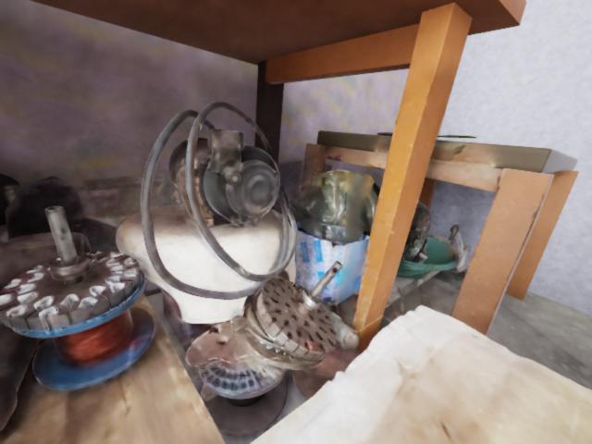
**What distance is the translucent plastic bag located at 353,208 from the camera at?
a. 120.0 centimeters b. 199.2 centimeters c. 72.3 centimeters d. 43.5 centimeters**
c. 72.3 centimeters

**need distance the stator located at 294,334 to the wire spool located at 83,366
a. 5.7 centimeters b. 16.8 centimeters c. 9.8 centimeters d. 29.0 centimeters**
d. 29.0 centimeters

**Give an estimate of the distance between the translucent plastic bag located at 353,208 and point 496,49.
a. 125.8 centimeters b. 257.0 centimeters**
a. 125.8 centimeters

